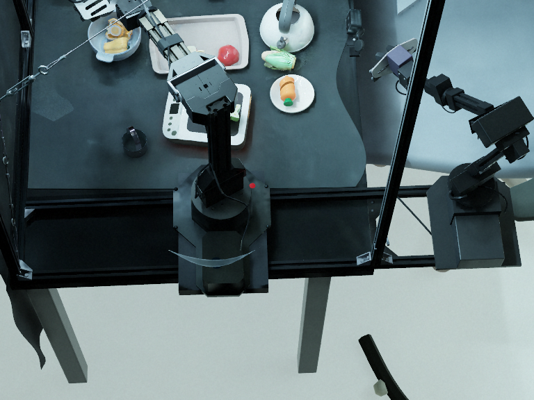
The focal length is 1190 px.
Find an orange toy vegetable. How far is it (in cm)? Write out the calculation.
Position in the image: (290, 94)
Opposite edges: (288, 84), (288, 106)
Size in pixels = 106 - 84 = 22 px
Physical size ≈ 4.9 cm
Depth = focal length * physical size / size in pixels = 1190 * 4.9 / 22 = 265.0 cm
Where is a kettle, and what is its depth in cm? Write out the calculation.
Position in the image: (287, 32)
Opposite edges: (268, 9), (305, 48)
Size in pixels = sqrt((305 - 268)^2 + (48 - 9)^2) = 54 px
Physical size ≈ 12.1 cm
Depth = focal length * physical size / size in pixels = 1190 * 12.1 / 54 = 266.6 cm
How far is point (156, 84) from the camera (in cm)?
266.9
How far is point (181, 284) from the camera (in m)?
2.42
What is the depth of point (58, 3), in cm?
276.3
